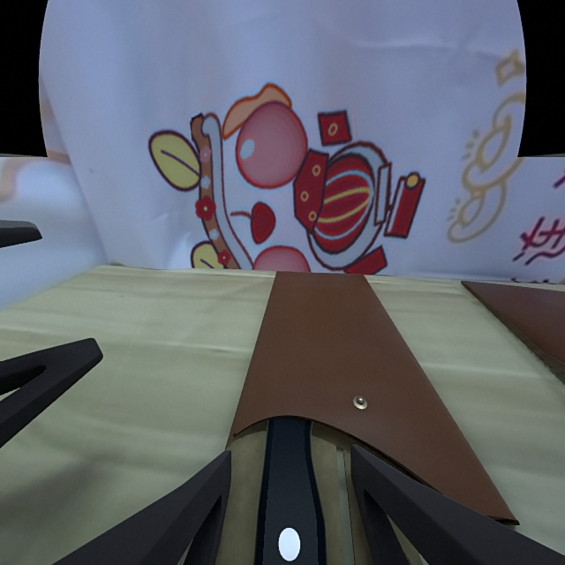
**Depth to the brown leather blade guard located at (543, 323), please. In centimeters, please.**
Its depth is about 18.2 cm.

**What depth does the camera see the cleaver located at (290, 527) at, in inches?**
Roughly 3.0 in.

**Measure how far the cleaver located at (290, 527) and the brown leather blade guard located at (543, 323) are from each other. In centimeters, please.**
I'd say 24.9 cm.

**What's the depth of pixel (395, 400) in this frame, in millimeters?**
119 mm or so.

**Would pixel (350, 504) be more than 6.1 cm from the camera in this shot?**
Yes.

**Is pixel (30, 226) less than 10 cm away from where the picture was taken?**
Yes.

